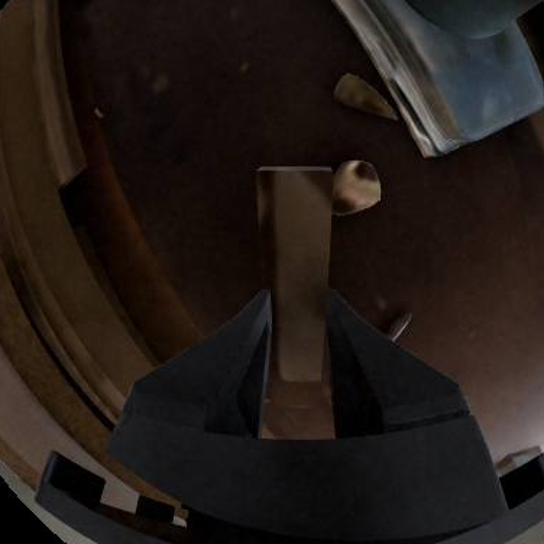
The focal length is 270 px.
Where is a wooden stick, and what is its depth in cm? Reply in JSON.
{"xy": [287, 207], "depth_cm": 9.6}
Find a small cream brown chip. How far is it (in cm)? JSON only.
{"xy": [356, 183], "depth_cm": 12.4}
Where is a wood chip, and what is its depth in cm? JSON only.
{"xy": [368, 99], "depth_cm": 12.1}
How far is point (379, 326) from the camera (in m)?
0.171
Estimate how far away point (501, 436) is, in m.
0.254
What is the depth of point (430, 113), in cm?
12.1
